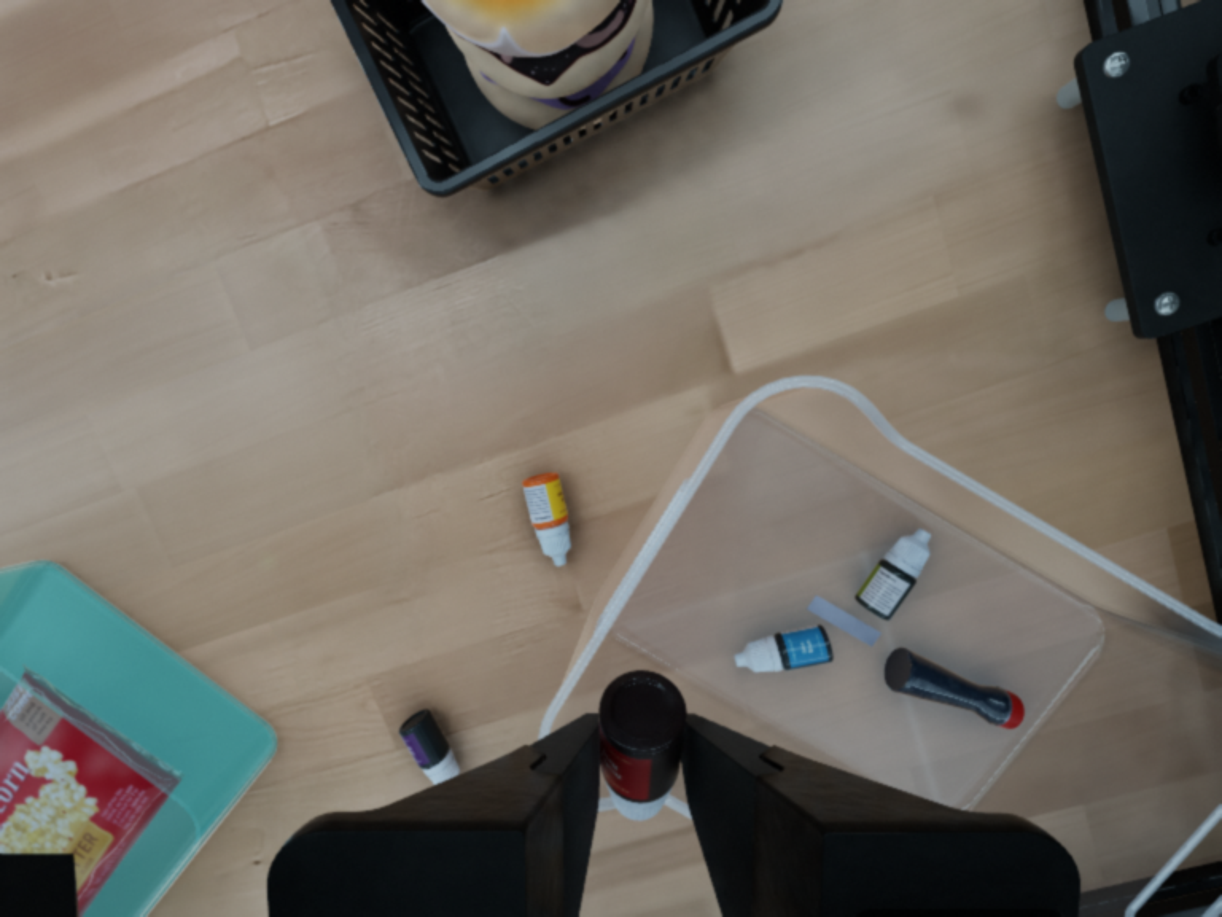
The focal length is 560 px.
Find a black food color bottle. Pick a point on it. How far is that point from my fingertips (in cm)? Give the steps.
Where the fingertips would meet: at (639, 723), depth ≈ 13.3 cm
Black food color bottle: at (877, 589), depth ≈ 27.0 cm
Forward = object depth − fingertip depth = 27.0 − 13.3 = 13.7 cm
Right of the fingertips ≈ 12.3 cm
Down from the fingertips ≈ 0.0 cm
Straight-line distance = √(forward² + right² + down²) = √(13.7² + 12.3² + 0.0²) = 18.4 cm
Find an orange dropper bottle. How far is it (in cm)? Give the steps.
Location: (548, 505)
Edge pixels: (539, 474), (552, 527)
Size in pixels = √((552 − 539)² + (527 − 474)²) = 55 px
Real size ≈ 2.8 cm
Depth = focal length × real size ÷ size in pixels = 560 × 2.8 ÷ 55 = 28.5 cm
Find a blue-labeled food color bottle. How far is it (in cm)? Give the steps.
Location: (802, 650)
Edge pixels: (735, 661), (830, 642)
Size in pixels = √((830 − 735)² + (661 − 642)²) = 97 px
Real size ≈ 4.7 cm
Depth = focal length × real size ÷ size in pixels = 560 × 4.7 ÷ 97 = 27.1 cm
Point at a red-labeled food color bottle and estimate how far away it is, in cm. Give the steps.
Location: (634, 718)
Edge pixels: (642, 670), (642, 803)
Size in pixels = 803 − 670 = 133 px
Real size ≈ 2.9 cm
Depth = focal length × real size ÷ size in pixels = 560 × 2.9 ÷ 133 = 12.2 cm
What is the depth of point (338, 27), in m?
0.263
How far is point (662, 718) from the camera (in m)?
0.117
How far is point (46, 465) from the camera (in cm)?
30.6
